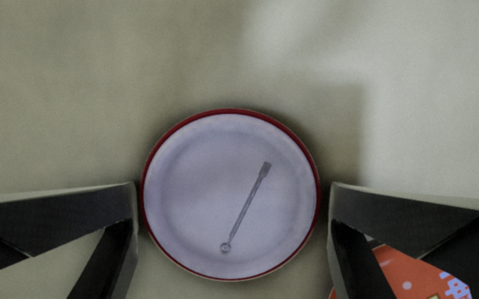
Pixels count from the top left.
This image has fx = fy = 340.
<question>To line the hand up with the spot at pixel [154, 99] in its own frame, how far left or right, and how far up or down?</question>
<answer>Left by 0.8 inches / up by 1.2 inches</answer>
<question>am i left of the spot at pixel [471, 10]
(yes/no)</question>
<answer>Yes</answer>
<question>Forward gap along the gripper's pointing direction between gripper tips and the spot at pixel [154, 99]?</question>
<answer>About 0.2 inches</answer>
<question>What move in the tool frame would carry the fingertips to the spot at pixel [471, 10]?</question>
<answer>Right by 2.5 inches / up by 2.1 inches / forward by 0.3 inches</answer>
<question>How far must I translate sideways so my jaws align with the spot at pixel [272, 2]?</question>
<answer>Right by 0.4 inches</answer>
